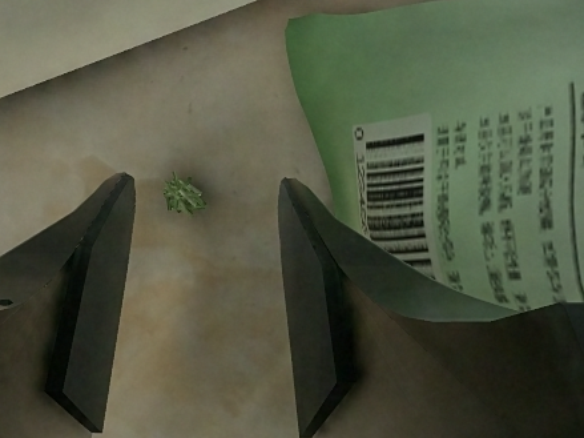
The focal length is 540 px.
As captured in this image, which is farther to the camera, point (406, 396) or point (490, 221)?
point (490, 221)

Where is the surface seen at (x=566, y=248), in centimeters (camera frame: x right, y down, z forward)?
(6.3, 0.7, 13.7)

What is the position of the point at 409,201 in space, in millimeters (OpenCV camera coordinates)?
(33, -5, 162)

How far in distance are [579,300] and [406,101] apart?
70 millimetres

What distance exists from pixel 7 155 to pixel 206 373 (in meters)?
0.11

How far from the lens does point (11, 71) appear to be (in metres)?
0.15

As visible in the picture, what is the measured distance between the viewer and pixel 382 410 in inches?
3.04

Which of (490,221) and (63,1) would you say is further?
(490,221)

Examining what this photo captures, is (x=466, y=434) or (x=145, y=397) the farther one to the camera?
(x=145, y=397)

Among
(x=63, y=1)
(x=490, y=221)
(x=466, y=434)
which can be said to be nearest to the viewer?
(x=466, y=434)

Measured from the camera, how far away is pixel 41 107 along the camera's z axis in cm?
18.4

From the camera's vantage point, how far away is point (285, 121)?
199 millimetres

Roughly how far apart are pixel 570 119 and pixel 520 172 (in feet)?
0.05

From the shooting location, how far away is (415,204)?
6.34 inches

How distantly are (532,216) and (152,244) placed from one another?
0.386ft

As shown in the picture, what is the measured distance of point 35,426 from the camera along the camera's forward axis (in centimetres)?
7.5

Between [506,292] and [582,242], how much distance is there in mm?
22

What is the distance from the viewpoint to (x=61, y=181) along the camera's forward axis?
0.602 ft

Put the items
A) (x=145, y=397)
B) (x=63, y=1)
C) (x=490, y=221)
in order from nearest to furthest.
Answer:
1. (x=63, y=1)
2. (x=490, y=221)
3. (x=145, y=397)

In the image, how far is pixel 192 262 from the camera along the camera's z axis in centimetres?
19.0

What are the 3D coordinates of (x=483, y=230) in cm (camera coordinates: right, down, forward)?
(4.9, 0.3, 14.9)

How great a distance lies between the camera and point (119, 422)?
0.597 ft

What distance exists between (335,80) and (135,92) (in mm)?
72
